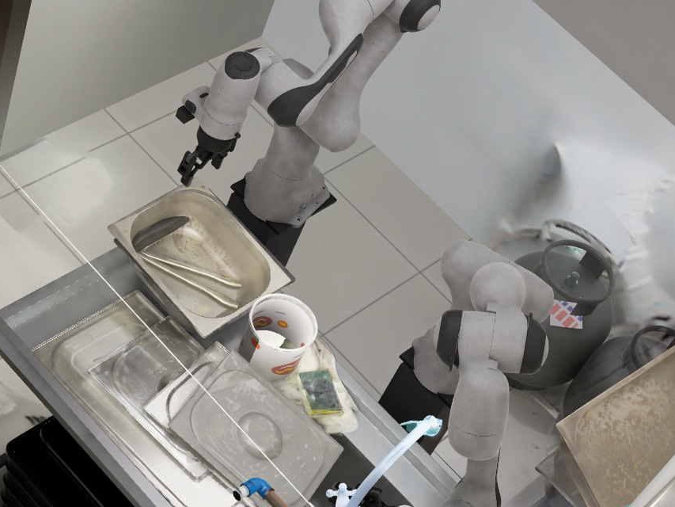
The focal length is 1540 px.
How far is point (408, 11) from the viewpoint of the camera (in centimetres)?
324.8

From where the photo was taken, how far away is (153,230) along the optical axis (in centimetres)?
343.8

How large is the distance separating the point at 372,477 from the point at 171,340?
752 mm

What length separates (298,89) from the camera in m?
3.06

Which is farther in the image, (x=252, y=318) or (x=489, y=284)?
(x=252, y=318)

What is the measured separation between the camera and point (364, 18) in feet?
10.35

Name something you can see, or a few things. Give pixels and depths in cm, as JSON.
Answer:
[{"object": "white plastic tap", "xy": [398, 450], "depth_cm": 269.4}, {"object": "small rectangular lid", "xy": [126, 380], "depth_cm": 317.5}, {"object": "steel pan", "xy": [216, 236], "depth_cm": 348.0}, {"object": "printed tub", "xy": [260, 341], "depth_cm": 325.2}]

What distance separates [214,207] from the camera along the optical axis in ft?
11.32

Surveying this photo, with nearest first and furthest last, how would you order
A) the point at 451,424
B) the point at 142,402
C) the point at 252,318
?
the point at 451,424, the point at 142,402, the point at 252,318

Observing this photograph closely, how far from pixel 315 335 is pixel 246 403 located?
0.692ft

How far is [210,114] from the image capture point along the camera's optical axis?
10.091 feet

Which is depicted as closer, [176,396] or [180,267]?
[176,396]

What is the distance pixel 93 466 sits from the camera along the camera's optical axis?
3.76 m

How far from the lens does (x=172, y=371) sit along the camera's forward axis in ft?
10.64

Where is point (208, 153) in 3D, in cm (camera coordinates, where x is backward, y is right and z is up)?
(-317.5, -26.5, 20.5)

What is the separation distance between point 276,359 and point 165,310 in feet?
0.90

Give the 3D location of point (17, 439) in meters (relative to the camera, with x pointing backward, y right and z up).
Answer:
(-3.753, -0.776, -0.449)

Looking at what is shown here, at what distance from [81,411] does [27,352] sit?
0.558 feet
